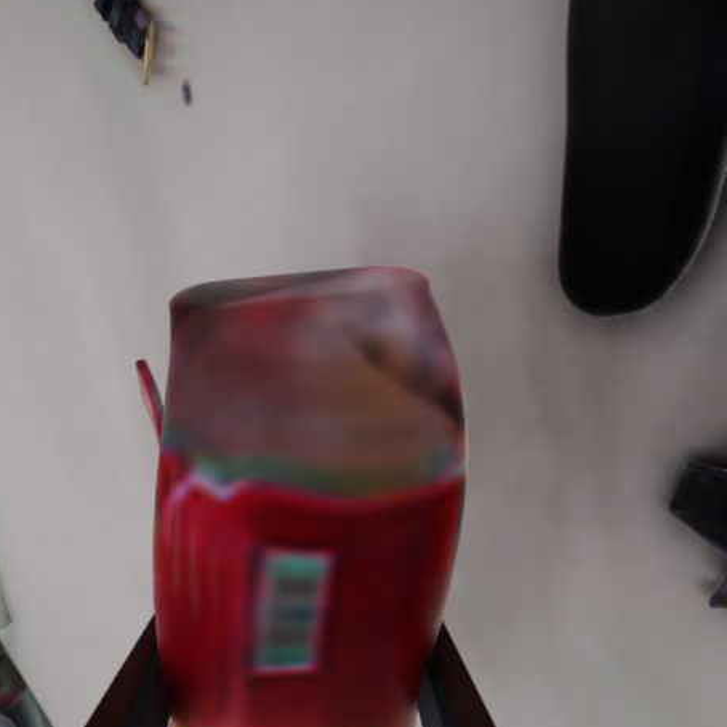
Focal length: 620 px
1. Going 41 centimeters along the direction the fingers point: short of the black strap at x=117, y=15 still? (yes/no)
No
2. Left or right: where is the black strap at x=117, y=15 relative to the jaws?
Left
